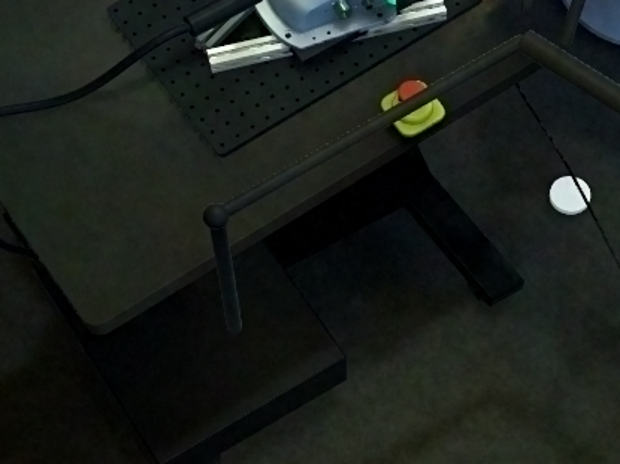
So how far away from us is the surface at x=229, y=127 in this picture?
2.62 m
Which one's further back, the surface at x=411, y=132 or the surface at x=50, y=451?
the surface at x=50, y=451
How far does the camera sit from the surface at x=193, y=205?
2.59 m
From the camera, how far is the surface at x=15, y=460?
3.21 m
